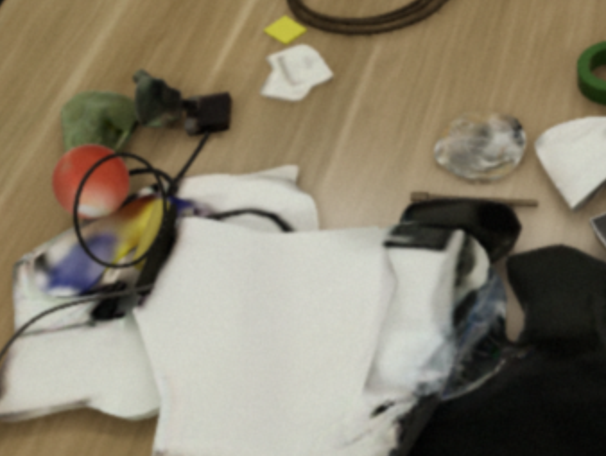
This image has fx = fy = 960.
the surface at <239, 144> to the green tape roll @ <597, 88> straight line: 14.0 in
which farther the surface at <95, 52> vs the green tape roll @ <597, 88>: The surface at <95, 52>
the surface at <569, 413> depth (from camera): 26.1 in
the surface at <372, 295> z distance from camera: 30.3 in
the surface at <95, 52> → the surface at <372, 295> length: 20.3 in
the surface at <239, 144> depth estimate: 38.5 in
Euclidean the surface at <569, 413>–the surface at <45, 349>: 18.2 in
estimated depth of the surface at <45, 349>: 34.4 in
